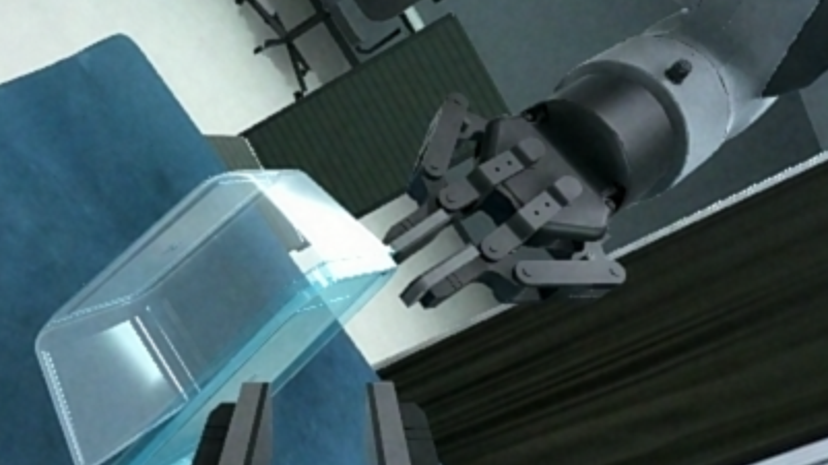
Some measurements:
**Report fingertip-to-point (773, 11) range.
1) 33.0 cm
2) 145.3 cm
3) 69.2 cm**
1

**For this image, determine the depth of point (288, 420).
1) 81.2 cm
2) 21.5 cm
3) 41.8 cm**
3

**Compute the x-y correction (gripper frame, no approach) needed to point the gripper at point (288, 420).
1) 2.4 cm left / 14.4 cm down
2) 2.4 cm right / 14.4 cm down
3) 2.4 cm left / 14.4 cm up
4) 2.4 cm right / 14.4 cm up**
1

